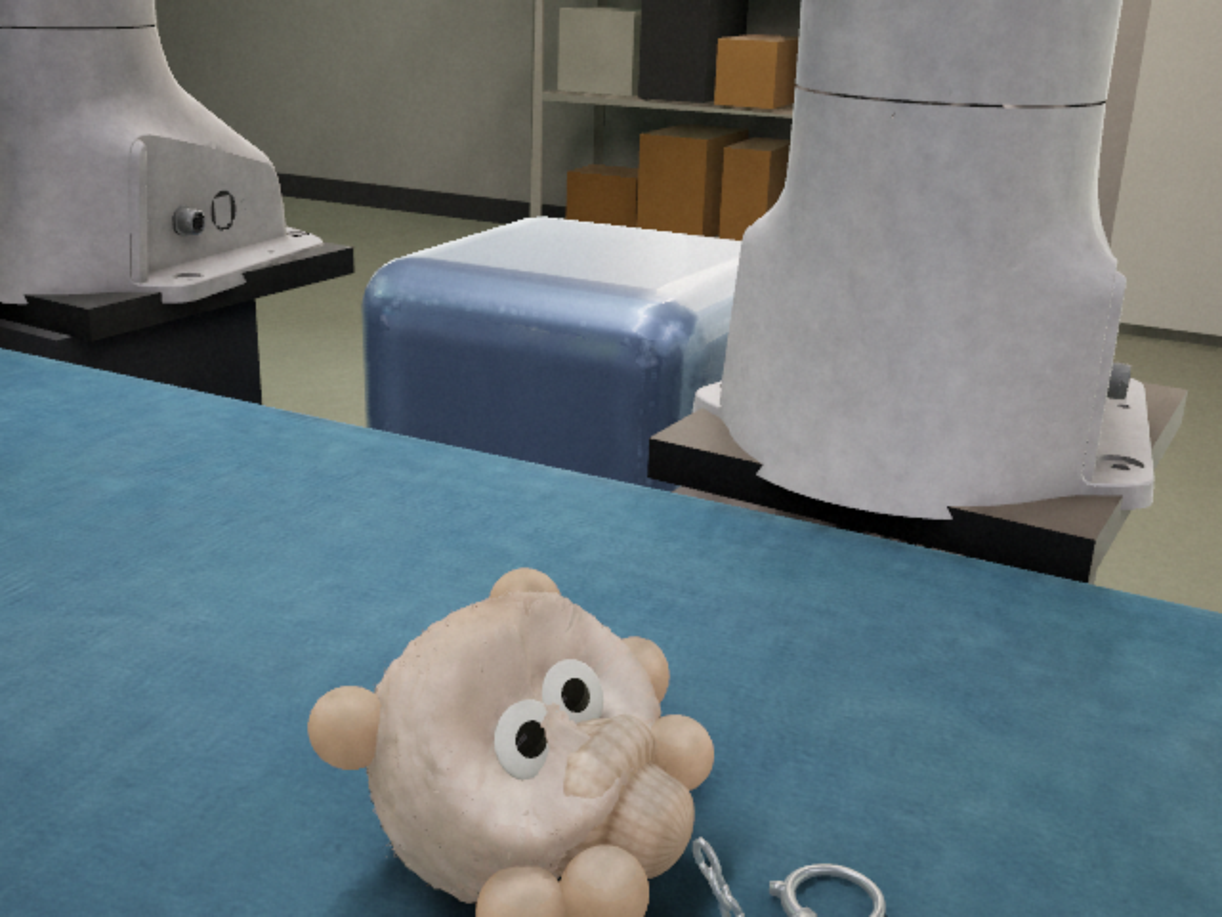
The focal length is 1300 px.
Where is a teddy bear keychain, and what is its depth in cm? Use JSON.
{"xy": [499, 791], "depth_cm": 25.9}
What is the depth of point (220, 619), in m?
0.392
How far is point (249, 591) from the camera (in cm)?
41.1
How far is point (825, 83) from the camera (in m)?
0.449
